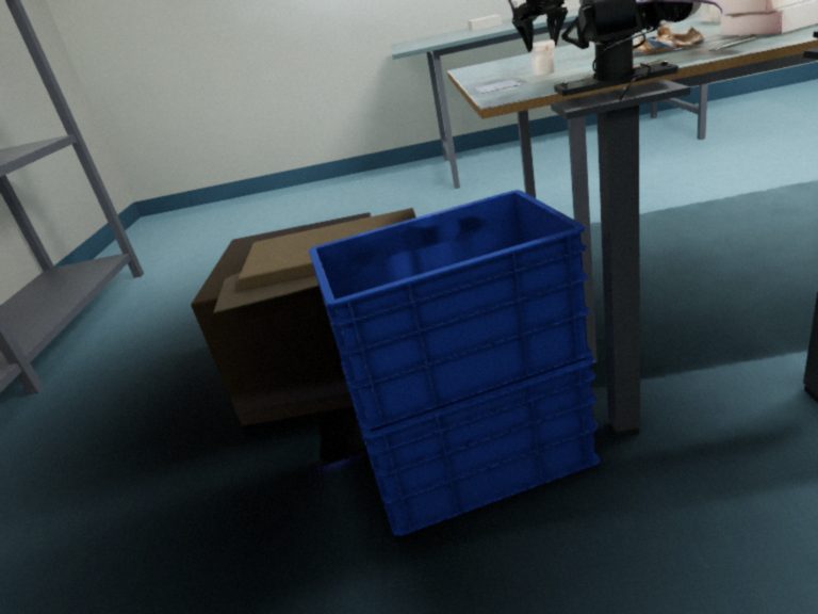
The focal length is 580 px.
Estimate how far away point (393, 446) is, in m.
1.121
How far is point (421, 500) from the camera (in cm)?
121.5
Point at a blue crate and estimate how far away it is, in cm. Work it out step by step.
Position in the image: (500, 321)
Edge pixels: (335, 339), (582, 266)
Apparent size = sqrt((582 - 335)^2 + (339 - 266)^2) = 258 px
True size ≈ 48.0 cm
Distance from the camera = focal length * true size / apparent size = 580 * 48.0 / 258 = 107.9 cm
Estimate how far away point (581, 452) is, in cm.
128.2
